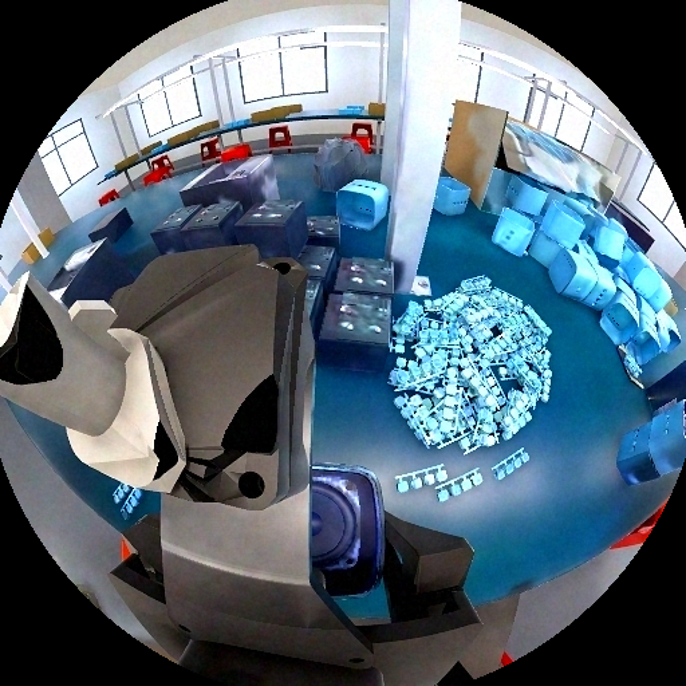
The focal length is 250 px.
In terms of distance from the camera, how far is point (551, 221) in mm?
321

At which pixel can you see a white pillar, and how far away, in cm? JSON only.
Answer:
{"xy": [433, 94], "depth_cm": 12.1}

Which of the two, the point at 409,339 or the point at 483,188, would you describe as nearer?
the point at 409,339

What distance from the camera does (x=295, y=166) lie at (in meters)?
0.661

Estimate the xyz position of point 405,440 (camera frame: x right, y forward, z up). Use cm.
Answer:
(6.2, 22.8, -9.6)

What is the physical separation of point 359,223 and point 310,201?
0.500 feet

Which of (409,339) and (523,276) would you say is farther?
(523,276)

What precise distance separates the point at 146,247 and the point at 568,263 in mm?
912

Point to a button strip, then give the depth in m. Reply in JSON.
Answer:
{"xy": [444, 497], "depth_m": 0.190}

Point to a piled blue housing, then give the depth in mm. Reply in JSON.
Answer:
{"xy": [603, 251], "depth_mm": 298}

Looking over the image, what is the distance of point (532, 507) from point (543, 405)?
0.419 ft

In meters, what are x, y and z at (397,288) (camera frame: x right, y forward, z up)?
(0.073, 0.326, 0.073)

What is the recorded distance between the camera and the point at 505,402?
0.799ft

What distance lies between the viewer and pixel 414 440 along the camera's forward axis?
228mm

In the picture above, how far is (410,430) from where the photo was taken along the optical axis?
0.766 feet

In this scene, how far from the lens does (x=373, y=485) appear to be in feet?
0.348

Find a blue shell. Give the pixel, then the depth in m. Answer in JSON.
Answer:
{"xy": [357, 213], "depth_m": 0.454}

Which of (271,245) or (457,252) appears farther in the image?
(457,252)

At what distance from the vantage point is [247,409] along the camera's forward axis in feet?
0.063

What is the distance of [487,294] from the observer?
0.330 meters

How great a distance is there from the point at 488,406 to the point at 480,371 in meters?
0.051
